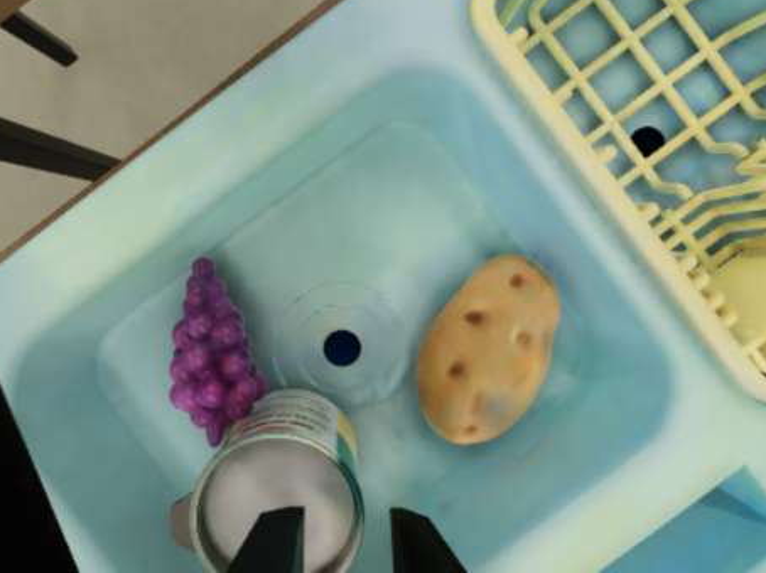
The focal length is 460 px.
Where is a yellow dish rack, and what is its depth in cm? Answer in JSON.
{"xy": [736, 337], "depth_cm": 15.9}
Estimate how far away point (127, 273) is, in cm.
16.9
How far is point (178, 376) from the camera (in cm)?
18.5
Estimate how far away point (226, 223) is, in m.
0.20
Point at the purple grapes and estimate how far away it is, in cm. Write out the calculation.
Position in the image: (208, 368)
Endpoints: (169, 366), (249, 337)
Span in the image = √((249 - 169)² + (366 - 337)²) = 85 px
Real span ≈ 3.5 cm
Distance = focal length × real span / span in the image = 460 × 3.5 / 85 = 18.9 cm
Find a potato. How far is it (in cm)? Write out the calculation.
Position in the image: (520, 315)
Endpoints: (444, 437), (533, 261)
Span in the image = √((533 - 444)² + (437 - 261)²) = 197 px
Real span ≈ 8.2 cm
Distance = focal length × real span / span in the image = 460 × 8.2 / 197 = 19.1 cm
